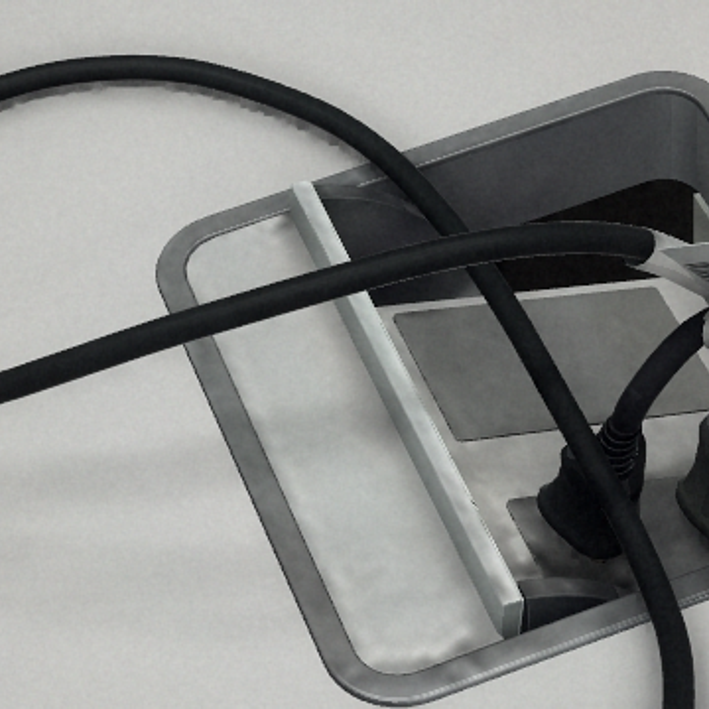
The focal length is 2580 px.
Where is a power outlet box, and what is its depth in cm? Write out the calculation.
Pixel: (420, 595)
Endpoints: (293, 517), (447, 448)
Size in pixels = sqrt((447 - 293)^2 + (517 - 448)^2) = 169 px
Actual size ≈ 4.0 cm
Distance from the camera = focal length * actual size / size in pixels = 2580 * 4.0 / 169 = 61.1 cm
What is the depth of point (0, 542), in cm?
60.8
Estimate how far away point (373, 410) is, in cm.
62.1
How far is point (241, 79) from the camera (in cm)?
69.3
